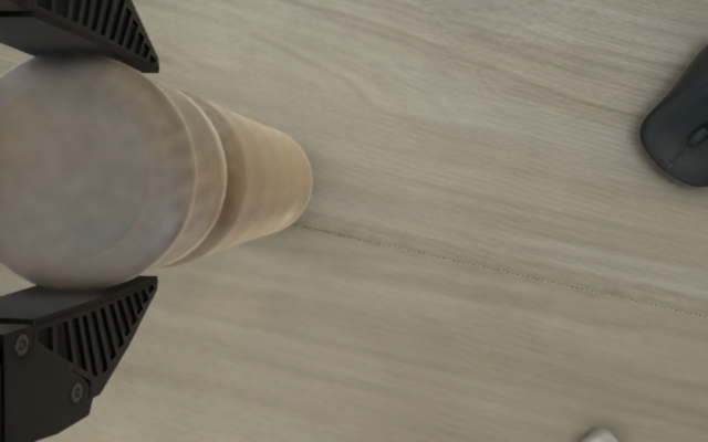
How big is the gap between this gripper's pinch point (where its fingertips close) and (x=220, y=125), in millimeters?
35

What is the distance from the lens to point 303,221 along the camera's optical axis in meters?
0.407

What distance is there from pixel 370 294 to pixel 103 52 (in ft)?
0.874

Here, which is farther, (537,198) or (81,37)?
(537,198)

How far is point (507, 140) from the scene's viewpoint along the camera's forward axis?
0.396m

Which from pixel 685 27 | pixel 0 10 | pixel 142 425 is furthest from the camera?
pixel 142 425

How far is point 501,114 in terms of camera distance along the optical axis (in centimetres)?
39.6

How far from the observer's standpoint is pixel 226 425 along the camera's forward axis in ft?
1.364

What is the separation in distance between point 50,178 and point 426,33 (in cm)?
28.4

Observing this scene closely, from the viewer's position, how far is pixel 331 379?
1.343 feet

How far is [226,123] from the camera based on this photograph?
0.708 ft

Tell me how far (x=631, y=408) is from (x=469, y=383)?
0.101 metres

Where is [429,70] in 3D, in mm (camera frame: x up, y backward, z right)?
(96, -398, 48)

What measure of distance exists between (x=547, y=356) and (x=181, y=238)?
0.940 feet

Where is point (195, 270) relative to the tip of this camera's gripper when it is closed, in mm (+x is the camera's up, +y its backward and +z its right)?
(-47, -209, -30)

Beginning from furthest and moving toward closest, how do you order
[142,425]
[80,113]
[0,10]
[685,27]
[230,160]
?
1. [142,425]
2. [685,27]
3. [230,160]
4. [80,113]
5. [0,10]

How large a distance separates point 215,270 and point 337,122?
0.413 feet

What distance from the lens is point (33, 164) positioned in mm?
168

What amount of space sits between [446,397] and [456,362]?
23 mm

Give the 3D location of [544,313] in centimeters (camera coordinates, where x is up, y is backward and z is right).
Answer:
(-5.8, -39.8, 12.1)

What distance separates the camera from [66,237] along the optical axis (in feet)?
0.553

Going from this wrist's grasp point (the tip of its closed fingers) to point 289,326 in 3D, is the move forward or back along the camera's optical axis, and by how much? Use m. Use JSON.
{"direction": "forward", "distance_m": 0.206}

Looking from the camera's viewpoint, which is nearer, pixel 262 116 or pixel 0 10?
pixel 0 10

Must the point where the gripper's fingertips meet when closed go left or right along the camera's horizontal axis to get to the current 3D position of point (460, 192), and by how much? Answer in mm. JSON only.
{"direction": "right", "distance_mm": 142}

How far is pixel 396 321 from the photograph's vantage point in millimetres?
405

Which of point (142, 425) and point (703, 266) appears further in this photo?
point (142, 425)

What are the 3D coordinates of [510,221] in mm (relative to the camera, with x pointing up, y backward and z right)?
(0, -398, 99)
